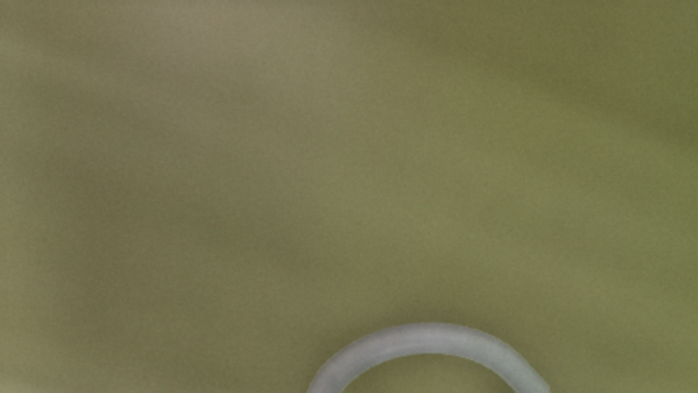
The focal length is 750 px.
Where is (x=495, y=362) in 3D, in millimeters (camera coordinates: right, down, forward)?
(22, 25, 111)

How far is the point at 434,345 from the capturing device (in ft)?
0.359

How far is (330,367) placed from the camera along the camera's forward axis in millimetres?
113

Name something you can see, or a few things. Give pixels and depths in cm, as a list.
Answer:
- white plastic ring [342,366]: 11.2 cm

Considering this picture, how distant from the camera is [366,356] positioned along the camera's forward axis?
11.1 cm

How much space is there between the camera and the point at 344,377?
112 mm

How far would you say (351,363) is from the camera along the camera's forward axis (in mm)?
111

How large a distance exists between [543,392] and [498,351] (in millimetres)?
11

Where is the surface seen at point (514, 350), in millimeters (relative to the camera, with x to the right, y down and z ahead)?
(25, 23, 114)

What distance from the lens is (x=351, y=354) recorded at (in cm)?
11.1

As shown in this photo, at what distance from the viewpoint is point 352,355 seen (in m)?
0.111

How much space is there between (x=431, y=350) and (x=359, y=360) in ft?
0.035

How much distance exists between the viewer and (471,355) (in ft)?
0.363
